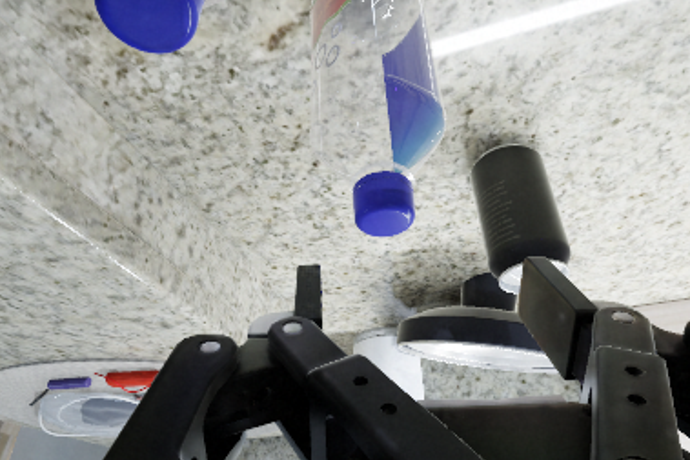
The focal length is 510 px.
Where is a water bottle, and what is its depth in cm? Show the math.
Location: (352, 10)
Edge pixels: (311, 69), (436, 69)
Apparent span = 436 - 311 = 125 px
Physical span ≈ 6.9 cm
Distance from the camera = focal length * physical span / apparent span = 510 * 6.9 / 125 = 28.2 cm
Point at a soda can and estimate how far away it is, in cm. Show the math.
Location: (514, 217)
Edge pixels: (480, 227), (556, 204)
Apparent span = sqrt((556 - 480)^2 + (227 - 204)^2) = 79 px
Physical span ≈ 6.2 cm
Distance from the camera = focal length * physical span / apparent span = 510 * 6.2 / 79 = 40.0 cm
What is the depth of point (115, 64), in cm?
37.4
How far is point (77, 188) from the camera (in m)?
0.38
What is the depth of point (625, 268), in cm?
66.2
